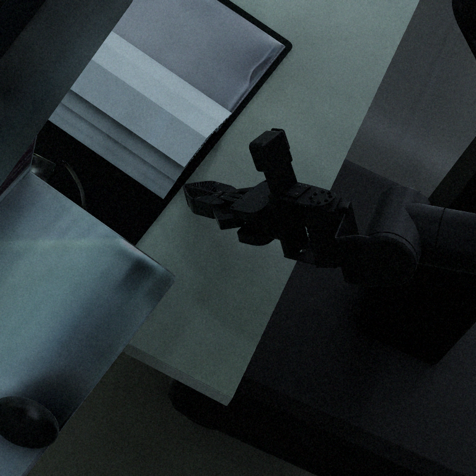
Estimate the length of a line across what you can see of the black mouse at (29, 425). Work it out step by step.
Actual size ≈ 5.5 cm
Opposite edges: (29, 399), (29, 448)
Apparent size = 448 − 399 = 49 px
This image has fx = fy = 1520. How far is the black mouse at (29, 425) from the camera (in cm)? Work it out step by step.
Distance = focal length × actual size ÷ apparent size = 1520 × 5.5 ÷ 49 = 170.6 cm
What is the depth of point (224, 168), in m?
2.163
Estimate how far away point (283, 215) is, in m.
1.954
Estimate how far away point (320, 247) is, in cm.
192.1
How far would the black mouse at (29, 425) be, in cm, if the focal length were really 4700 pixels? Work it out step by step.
Distance = focal length × actual size ÷ apparent size = 4700 × 5.5 ÷ 49 = 527.6 cm
